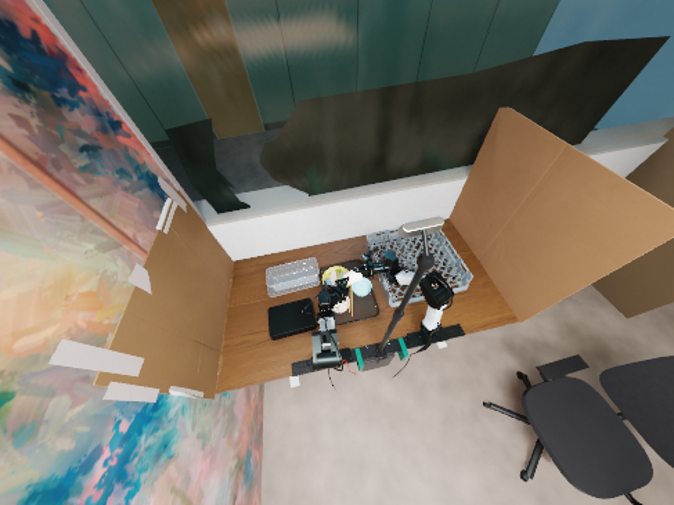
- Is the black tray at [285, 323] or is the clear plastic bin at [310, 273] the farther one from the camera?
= clear plastic bin
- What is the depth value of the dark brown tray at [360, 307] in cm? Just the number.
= 128.2
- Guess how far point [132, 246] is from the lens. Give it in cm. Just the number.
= 74.5
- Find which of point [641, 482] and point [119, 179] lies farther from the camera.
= point [641, 482]
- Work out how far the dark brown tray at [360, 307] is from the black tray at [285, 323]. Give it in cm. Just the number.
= 42.8
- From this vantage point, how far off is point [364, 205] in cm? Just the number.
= 138.2
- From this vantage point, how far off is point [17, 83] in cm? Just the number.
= 51.2
